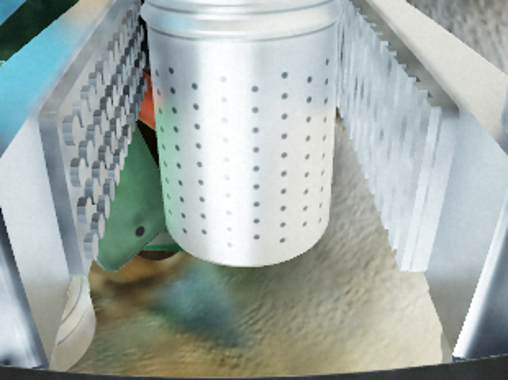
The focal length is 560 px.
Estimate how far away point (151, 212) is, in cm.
12.7
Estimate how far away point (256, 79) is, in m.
0.090
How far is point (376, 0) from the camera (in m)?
0.087
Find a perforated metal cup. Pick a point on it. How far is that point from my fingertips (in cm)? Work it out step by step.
Where the fingertips would meet: at (239, 42), depth: about 10.5 cm
Perforated metal cup: at (259, 185), depth: about 9.8 cm
Forward = object depth - fingertip depth = 9.8 - 10.5 = -0.7 cm
Right of the fingertips: about 0.3 cm
Down from the fingertips: about 2.6 cm
Total distance = sqrt(forward^2 + right^2 + down^2) = sqrt((-0.7)^2 + 0.3^2 + 2.6^2) = 2.7 cm
